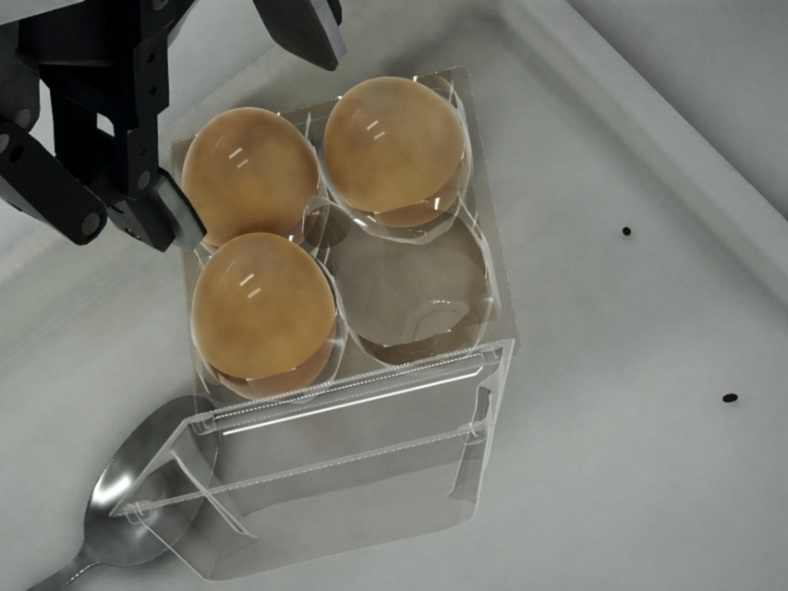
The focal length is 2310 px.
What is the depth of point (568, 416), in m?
0.72
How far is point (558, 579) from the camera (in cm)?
69.9
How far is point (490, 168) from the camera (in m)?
0.78
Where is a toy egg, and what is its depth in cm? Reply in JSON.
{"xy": [409, 126], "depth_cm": 71.4}
